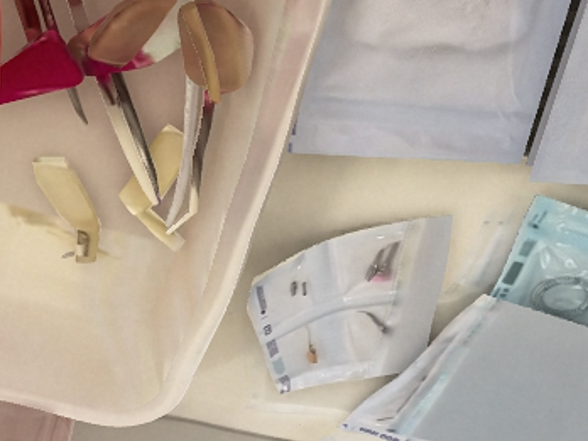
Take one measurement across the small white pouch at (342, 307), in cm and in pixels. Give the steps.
Real size ~ 9.9 cm
Edges: (253, 324), (440, 289)
Size in the image = sqrt((440 - 253)**2 + (324 - 289)**2) = 190 px
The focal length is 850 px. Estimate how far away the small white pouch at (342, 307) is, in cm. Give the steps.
Distance = focal length * real size / size in the image = 850 * 9.9 / 190 = 44.3 cm
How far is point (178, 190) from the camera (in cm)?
36.5
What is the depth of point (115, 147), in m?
0.371
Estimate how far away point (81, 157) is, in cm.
37.6
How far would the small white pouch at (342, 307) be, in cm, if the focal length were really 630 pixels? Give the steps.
Distance = focal length * real size / size in the image = 630 * 9.9 / 190 = 32.8 cm
